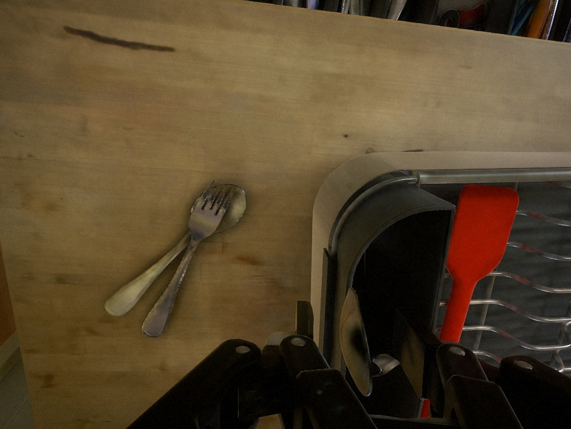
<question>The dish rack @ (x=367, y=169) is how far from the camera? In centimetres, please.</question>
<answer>Around 22.6 cm</answer>
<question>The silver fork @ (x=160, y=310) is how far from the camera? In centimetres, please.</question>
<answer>Around 35.4 cm</answer>
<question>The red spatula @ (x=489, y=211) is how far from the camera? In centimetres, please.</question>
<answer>Around 28.5 cm</answer>
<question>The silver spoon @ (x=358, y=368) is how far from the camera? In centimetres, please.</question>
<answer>Around 13.8 cm</answer>
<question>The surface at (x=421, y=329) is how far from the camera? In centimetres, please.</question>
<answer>Around 13.6 cm</answer>
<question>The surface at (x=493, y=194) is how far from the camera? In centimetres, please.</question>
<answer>Around 28.1 cm</answer>
